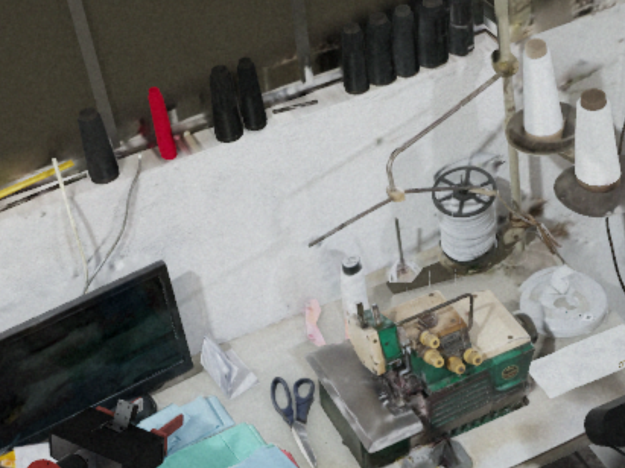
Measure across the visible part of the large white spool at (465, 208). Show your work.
Real size ≈ 21.5 cm
Endpoints: (462, 165), (471, 276)
Size in pixels = √((471 - 462)² + (276 - 165)²) = 111 px
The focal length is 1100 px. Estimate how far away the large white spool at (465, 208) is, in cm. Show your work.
Depth = focal length × real size / size in pixels = 1100 × 21.5 / 111 = 213.1 cm
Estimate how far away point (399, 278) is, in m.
2.099
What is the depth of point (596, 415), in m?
1.134
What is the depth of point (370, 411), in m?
1.793
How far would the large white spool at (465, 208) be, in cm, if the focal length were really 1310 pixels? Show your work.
Depth = focal length × real size / size in pixels = 1310 × 21.5 / 111 = 253.7 cm
